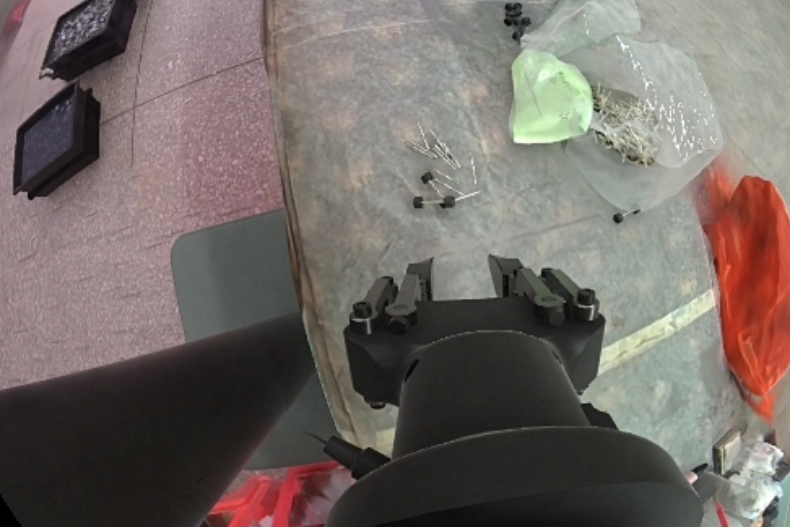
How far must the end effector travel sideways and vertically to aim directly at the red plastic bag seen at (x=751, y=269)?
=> Right 30.3 cm, down 3.2 cm
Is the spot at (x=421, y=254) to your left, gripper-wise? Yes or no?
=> Yes
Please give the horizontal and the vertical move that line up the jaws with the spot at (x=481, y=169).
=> Right 1.9 cm, up 5.5 cm
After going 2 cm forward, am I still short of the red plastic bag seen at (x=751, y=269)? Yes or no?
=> Yes
